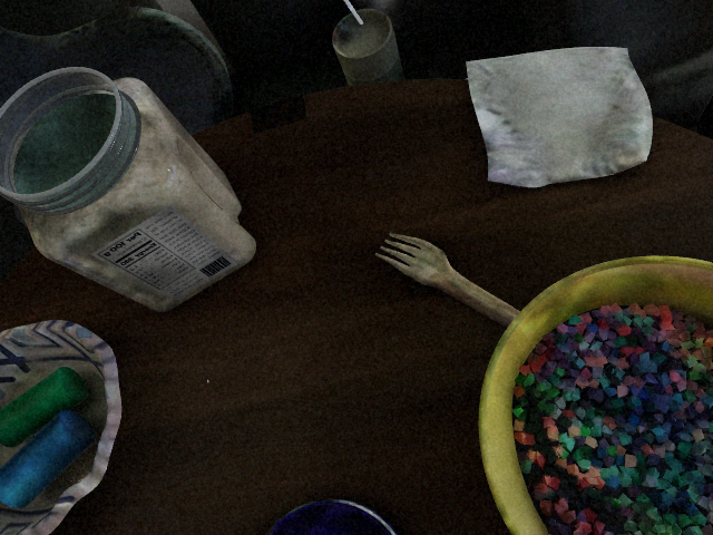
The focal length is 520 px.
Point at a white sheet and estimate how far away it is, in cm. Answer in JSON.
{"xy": [567, 118], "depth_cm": 37.7}
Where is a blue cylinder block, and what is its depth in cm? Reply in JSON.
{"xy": [51, 458], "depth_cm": 34.3}
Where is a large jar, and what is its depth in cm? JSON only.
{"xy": [126, 233], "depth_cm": 30.3}
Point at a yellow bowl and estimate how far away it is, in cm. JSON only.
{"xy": [569, 295], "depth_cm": 28.5}
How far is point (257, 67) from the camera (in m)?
1.415
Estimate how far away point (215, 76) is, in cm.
141.6
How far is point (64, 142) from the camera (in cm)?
32.0
